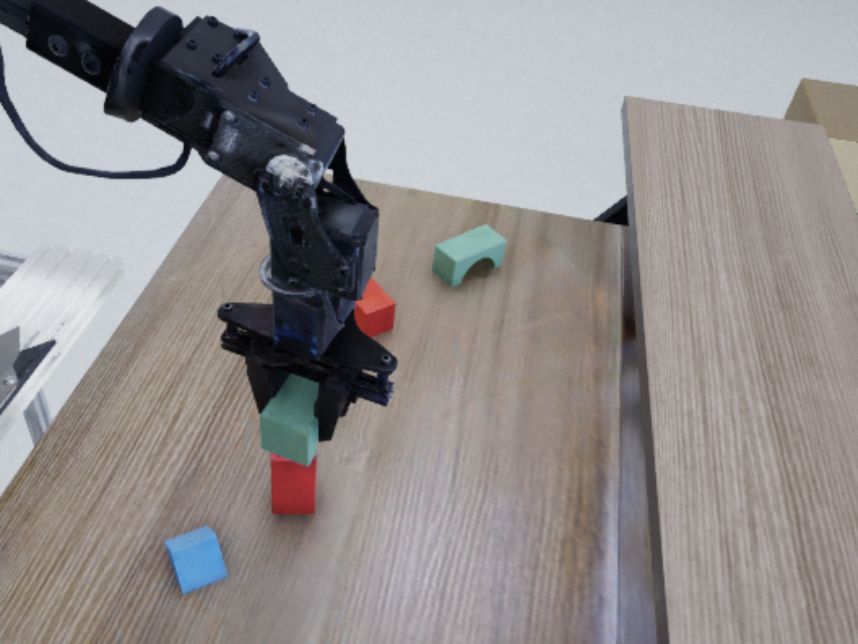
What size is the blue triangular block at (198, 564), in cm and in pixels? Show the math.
Physical size: about 3.5 cm
Edges: (187, 533), (206, 585)
Size in pixels = sqrt((206 - 187)^2 + (585 - 533)^2) = 55 px
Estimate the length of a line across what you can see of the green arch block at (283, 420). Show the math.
Physical size: about 3.2 cm
Edges: (260, 420), (318, 420)
Size in pixels = 318 - 260 = 58 px
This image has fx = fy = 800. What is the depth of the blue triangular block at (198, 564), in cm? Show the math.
Depth = focal length * physical size / size in pixels = 800 * 3.5 / 55 = 50.9 cm
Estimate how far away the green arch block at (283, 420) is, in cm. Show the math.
Depth = focal length * physical size / size in pixels = 800 * 3.2 / 58 = 44.1 cm
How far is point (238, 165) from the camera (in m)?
0.34
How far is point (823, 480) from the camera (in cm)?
40.6
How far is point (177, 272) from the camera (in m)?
0.72
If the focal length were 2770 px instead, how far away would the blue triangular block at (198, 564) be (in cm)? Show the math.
Depth = focal length * physical size / size in pixels = 2770 * 3.5 / 55 = 176.3 cm
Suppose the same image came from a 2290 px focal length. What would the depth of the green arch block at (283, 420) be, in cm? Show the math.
Depth = focal length * physical size / size in pixels = 2290 * 3.2 / 58 = 126.3 cm
